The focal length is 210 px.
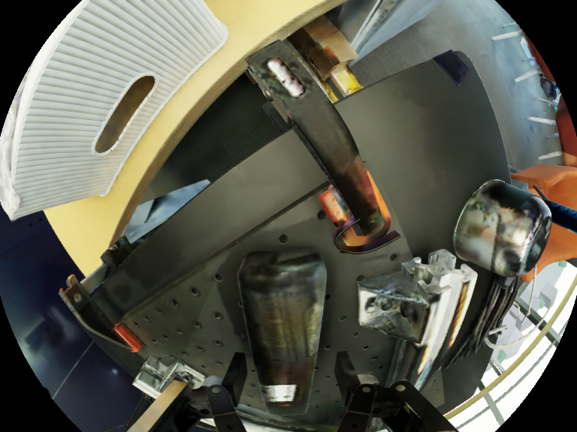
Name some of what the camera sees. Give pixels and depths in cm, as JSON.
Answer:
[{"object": "long black box", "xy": [277, 350], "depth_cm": 10.6}, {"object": "white basket", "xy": [134, 43], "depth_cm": 8.6}, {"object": "shiny metallic cup", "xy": [500, 240], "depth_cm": 8.4}]

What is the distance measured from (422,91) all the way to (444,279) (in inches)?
4.74

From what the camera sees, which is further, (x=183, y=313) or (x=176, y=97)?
(x=176, y=97)

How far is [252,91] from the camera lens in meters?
0.82

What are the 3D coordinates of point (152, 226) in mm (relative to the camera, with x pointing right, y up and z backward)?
(-357, -27, -462)

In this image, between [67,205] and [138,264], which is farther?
[67,205]

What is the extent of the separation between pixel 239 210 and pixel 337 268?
7.0 centimetres

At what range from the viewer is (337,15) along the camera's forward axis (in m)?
0.43

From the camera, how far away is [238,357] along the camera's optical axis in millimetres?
113

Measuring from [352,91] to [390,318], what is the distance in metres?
0.60

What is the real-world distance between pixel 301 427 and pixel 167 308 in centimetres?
27.7

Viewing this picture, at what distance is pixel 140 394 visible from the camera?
786 millimetres

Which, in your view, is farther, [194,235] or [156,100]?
[156,100]

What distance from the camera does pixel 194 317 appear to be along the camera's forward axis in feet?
0.45

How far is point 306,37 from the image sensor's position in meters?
0.44

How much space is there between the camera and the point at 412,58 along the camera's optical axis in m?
0.73

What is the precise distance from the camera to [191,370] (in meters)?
0.16

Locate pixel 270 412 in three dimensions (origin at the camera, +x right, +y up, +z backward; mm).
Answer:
(-18, -205, -144)
